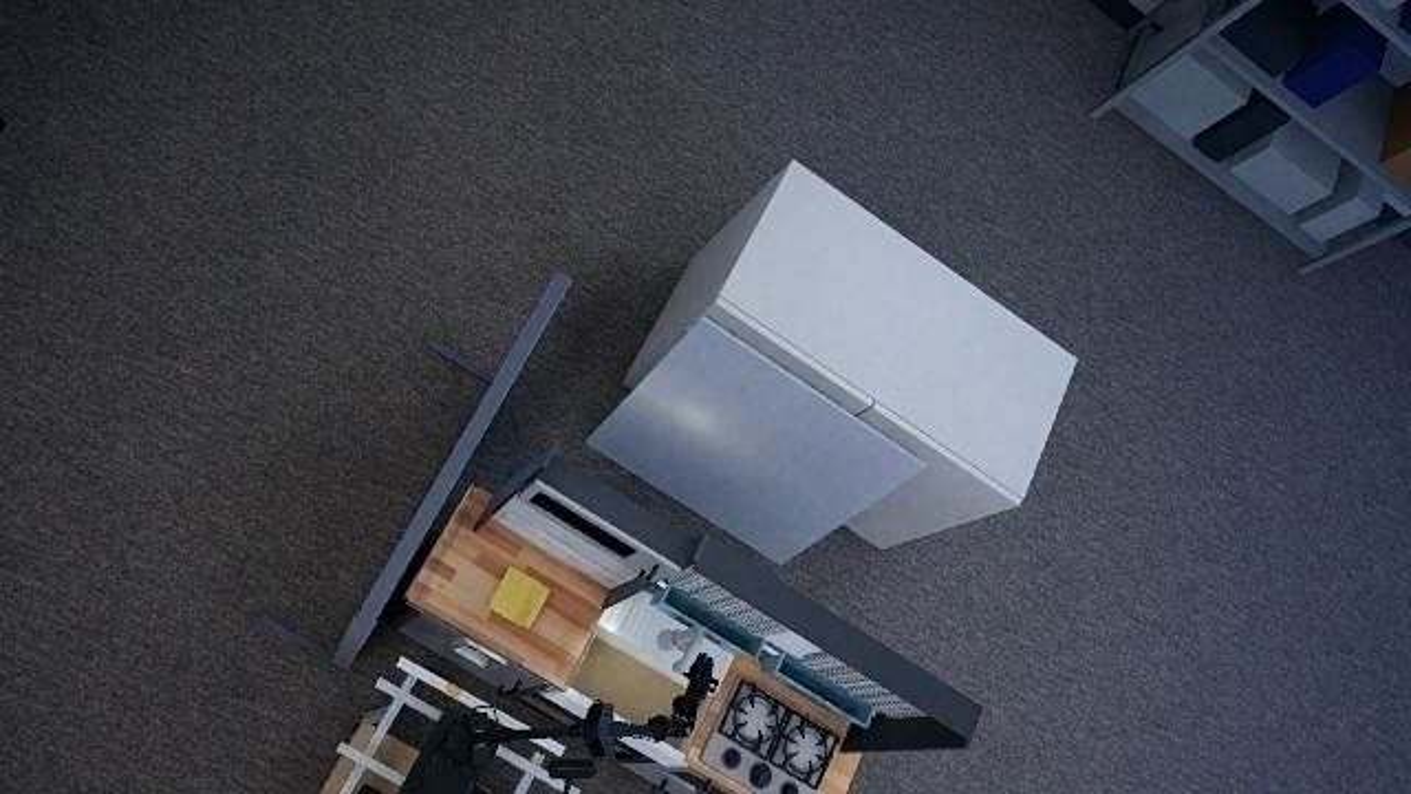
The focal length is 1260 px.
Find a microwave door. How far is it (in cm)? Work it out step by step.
Position in the image: (602, 530)
Edge pixels: (523, 491), (663, 577)
Apparent span = √((663 - 523)² + (577 - 491)²) = 164 px
Real span ≈ 31.5 cm
Distance from the camera = focal length · real span / apparent span = 1260 · 31.5 / 164 = 242.0 cm
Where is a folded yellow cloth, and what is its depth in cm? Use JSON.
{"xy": [516, 598], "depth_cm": 271.3}
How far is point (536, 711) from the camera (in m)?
3.175
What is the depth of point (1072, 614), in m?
3.886
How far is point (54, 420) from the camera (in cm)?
295.4
